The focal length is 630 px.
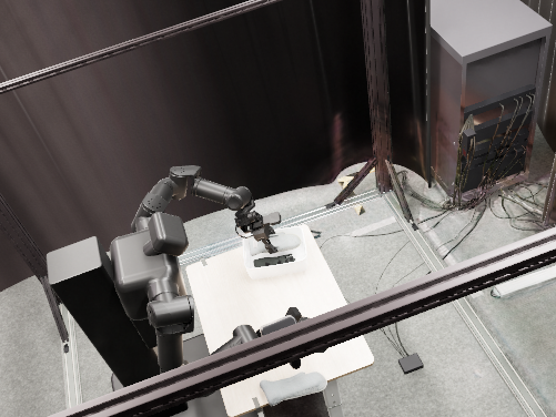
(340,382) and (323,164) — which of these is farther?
(323,164)

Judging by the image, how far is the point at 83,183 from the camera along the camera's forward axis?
11.809 feet

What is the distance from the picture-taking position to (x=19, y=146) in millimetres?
3394

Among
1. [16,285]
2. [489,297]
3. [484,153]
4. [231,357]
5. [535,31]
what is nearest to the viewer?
[231,357]

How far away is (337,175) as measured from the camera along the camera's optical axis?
158.79 inches

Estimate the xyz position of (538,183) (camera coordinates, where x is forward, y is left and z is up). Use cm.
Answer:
(368.6, -151.3, 14.4)

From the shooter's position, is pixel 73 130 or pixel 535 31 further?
pixel 73 130

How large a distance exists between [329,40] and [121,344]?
2025mm

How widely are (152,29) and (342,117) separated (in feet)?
4.097

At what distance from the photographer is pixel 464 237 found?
3511 mm

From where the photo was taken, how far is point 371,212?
3.772 m

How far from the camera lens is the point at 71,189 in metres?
3.604

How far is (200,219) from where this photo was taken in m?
3.985

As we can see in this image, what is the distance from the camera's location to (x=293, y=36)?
337.3 cm

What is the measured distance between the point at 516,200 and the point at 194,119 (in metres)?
1.893

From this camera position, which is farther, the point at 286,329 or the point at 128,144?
the point at 128,144

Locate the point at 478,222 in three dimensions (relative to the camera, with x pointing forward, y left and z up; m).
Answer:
(3.578, -1.135, -0.079)

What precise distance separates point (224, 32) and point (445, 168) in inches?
56.47

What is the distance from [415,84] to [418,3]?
19.61 inches

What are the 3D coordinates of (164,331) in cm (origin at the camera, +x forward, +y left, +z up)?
(201.1, 36.4, -39.4)

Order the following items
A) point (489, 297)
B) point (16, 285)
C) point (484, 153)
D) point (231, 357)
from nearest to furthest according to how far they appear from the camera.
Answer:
point (231, 357) → point (489, 297) → point (484, 153) → point (16, 285)

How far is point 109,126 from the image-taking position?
135.85 inches

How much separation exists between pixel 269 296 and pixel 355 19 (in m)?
1.591
